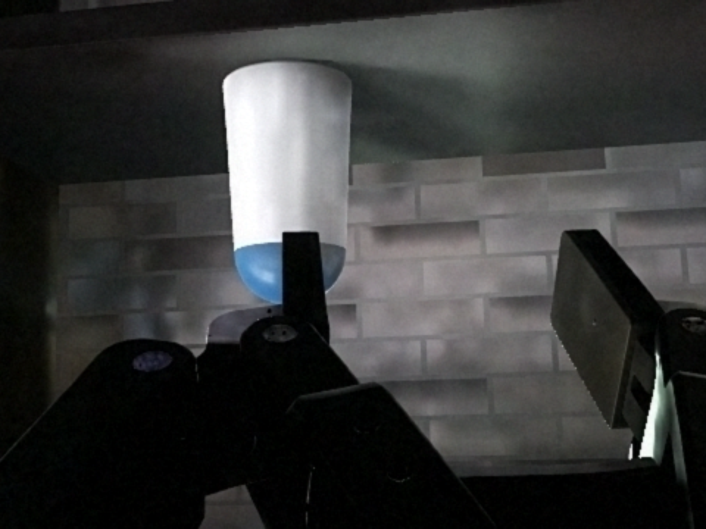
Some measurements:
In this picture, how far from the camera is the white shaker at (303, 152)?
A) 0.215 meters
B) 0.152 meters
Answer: A) 0.215 meters
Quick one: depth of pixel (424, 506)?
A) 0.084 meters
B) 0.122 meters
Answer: A) 0.084 meters
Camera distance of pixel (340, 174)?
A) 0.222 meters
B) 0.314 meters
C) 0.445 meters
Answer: A) 0.222 meters
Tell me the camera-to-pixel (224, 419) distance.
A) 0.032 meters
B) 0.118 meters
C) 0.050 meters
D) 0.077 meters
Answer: B) 0.118 meters
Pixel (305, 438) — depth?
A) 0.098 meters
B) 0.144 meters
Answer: A) 0.098 meters
